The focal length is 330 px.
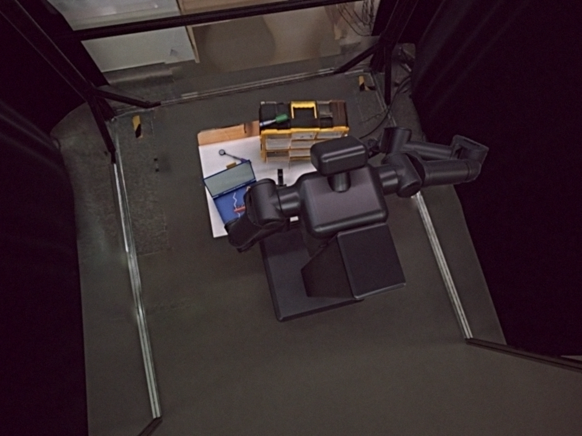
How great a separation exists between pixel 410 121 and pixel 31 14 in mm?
2522

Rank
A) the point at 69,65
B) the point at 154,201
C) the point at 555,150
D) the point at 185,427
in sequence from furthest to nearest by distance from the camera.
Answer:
the point at 154,201
the point at 185,427
the point at 69,65
the point at 555,150

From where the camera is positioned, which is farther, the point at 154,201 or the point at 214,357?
the point at 154,201

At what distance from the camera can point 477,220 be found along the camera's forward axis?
88.15 inches

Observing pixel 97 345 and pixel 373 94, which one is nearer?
pixel 97 345

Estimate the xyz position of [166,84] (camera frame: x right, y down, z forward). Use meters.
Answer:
(-0.957, -1.031, 2.506)

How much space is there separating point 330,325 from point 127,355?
1303 mm

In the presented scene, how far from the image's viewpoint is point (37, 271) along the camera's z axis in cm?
174.5

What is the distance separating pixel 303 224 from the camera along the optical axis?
1.016m

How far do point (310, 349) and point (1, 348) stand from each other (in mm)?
1587

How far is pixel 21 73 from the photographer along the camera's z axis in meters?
1.958

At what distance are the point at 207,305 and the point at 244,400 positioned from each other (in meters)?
0.630

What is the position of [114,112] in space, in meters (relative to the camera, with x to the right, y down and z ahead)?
(-1.268, -0.758, 2.344)

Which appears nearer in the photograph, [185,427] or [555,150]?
[555,150]

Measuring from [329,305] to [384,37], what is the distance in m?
1.844

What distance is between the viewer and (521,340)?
2041 millimetres

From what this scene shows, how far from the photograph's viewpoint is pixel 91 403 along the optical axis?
1977 millimetres

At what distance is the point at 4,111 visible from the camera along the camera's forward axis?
187.5 centimetres

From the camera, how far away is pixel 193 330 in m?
2.105

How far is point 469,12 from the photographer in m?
1.860

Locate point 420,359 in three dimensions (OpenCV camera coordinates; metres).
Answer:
(0.851, 0.934, 2.141)

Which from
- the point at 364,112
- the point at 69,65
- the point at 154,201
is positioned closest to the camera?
the point at 69,65

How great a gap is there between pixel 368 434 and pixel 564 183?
178.4cm
